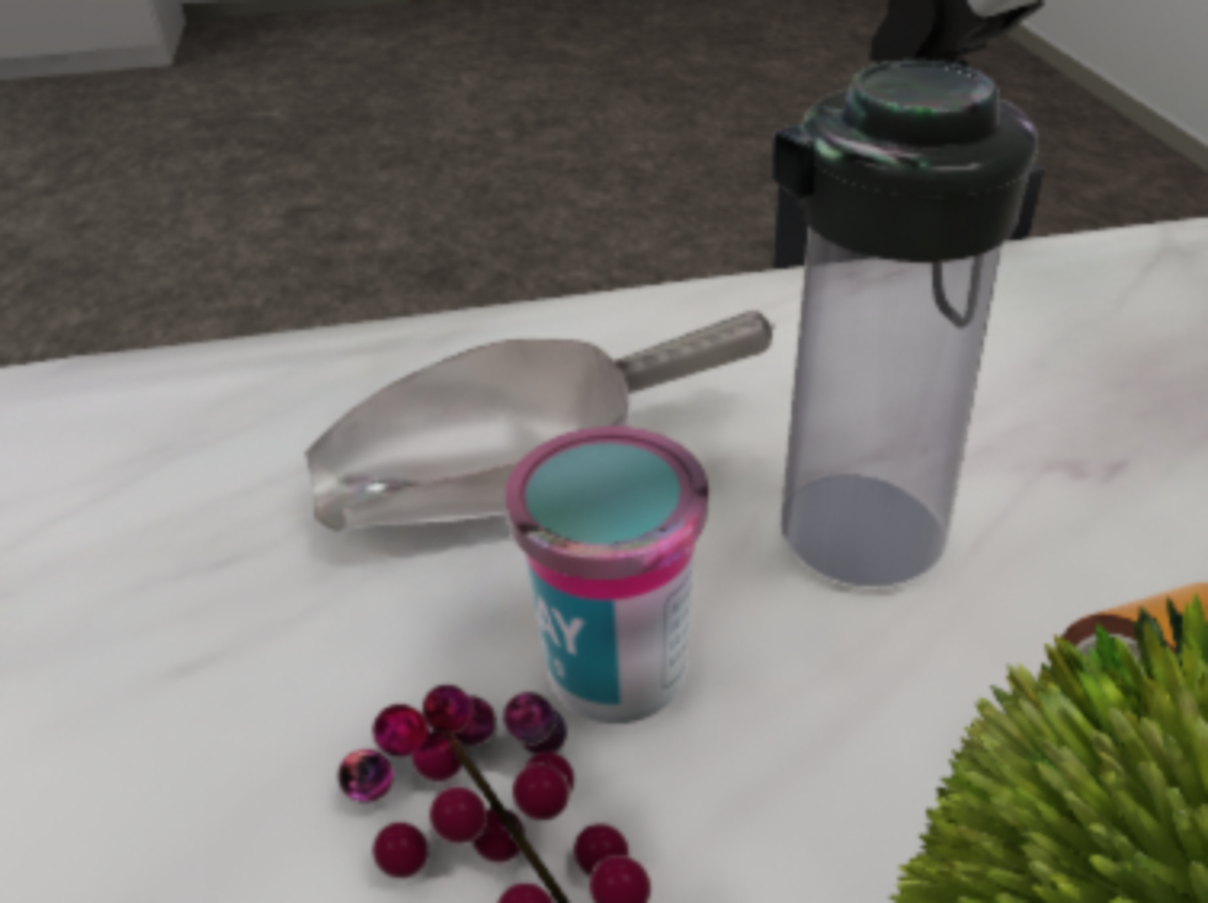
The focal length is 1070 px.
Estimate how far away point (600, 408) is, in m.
0.530
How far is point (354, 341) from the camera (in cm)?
63.3
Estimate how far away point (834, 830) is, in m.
0.382
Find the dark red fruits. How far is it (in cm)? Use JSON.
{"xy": [363, 782], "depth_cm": 37.8}
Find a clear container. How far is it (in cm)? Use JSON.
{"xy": [879, 405], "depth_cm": 40.6}
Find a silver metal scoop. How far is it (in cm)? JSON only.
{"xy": [446, 446], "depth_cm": 53.3}
